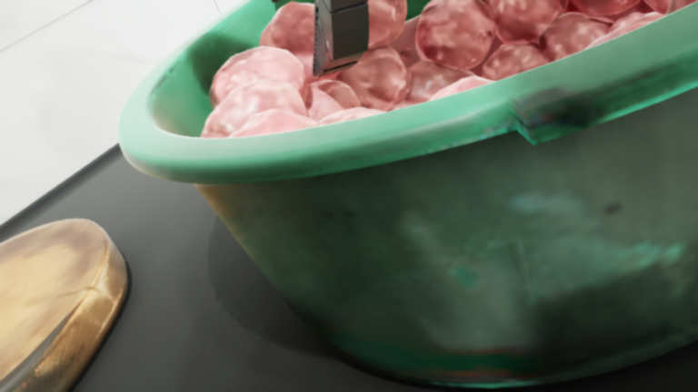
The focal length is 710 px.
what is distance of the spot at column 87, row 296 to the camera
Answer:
50.7cm
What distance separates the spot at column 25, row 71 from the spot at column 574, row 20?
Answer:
58.9cm
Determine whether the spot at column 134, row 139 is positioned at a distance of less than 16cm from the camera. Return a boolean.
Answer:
False
